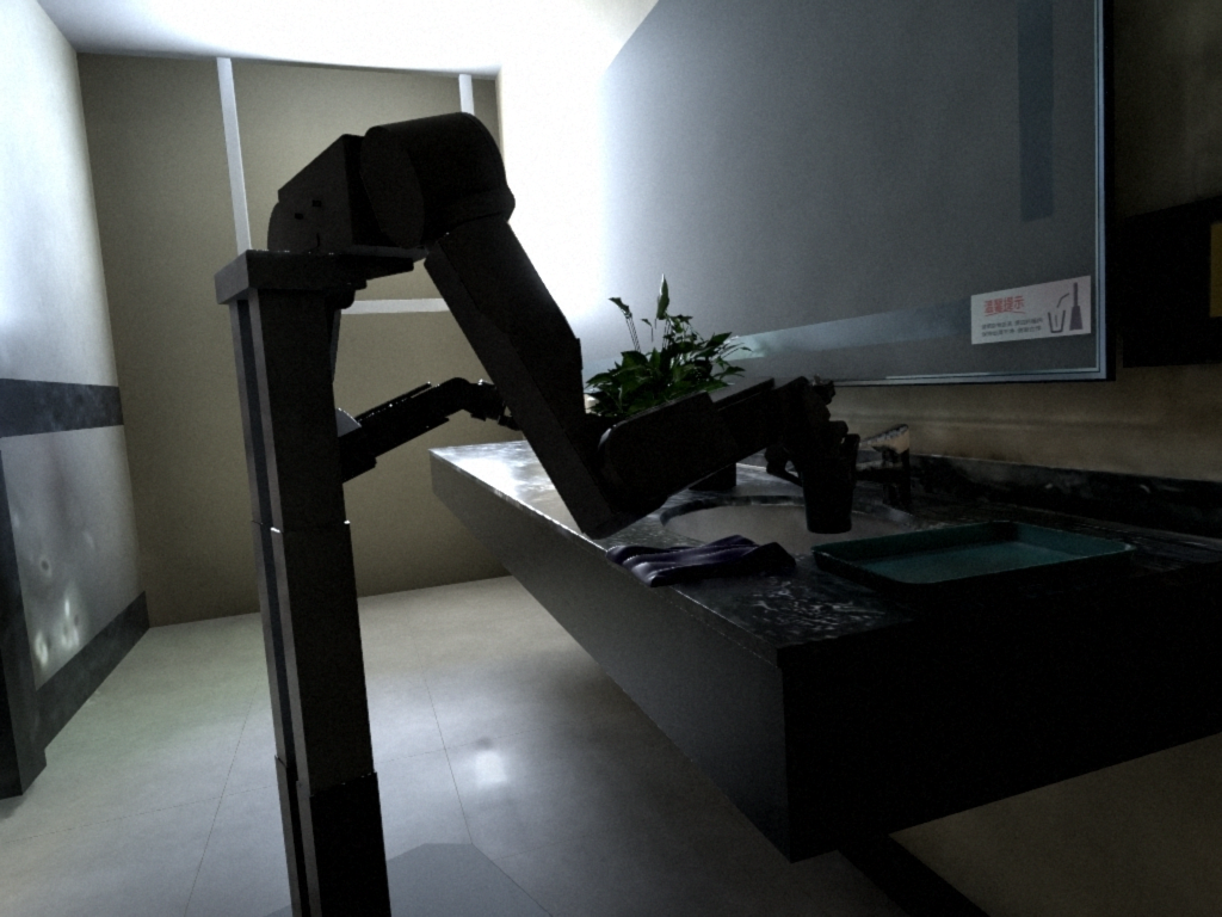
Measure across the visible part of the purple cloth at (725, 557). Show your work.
Actual size ≈ 19.0 cm
Edges: (624, 567), (787, 552)
Size in pixels = √((787 − 624)² + (567 − 552)²) = 164 px
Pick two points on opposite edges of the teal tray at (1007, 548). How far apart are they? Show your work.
Actual size ≈ 29.6 cm
Edges: (841, 578), (1116, 541)
Size in pixels = √((1116 − 841)² + (578 − 541)²) = 277 px
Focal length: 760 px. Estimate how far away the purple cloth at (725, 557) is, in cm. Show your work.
Depth = focal length × actual size ÷ size in pixels = 760 × 19.0 ÷ 164 = 88.0 cm
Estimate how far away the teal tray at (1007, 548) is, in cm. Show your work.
Depth = focal length × actual size ÷ size in pixels = 760 × 29.6 ÷ 277 = 81.2 cm
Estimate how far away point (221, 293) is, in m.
0.903
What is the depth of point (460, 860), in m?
1.307
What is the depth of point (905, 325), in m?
1.226
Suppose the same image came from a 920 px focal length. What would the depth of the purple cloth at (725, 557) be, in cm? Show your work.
Depth = focal length × actual size ÷ size in pixels = 920 × 19.0 ÷ 164 = 106.6 cm
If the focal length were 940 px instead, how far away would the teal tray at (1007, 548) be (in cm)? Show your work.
Depth = focal length × actual size ÷ size in pixels = 940 × 29.6 ÷ 277 = 100.4 cm
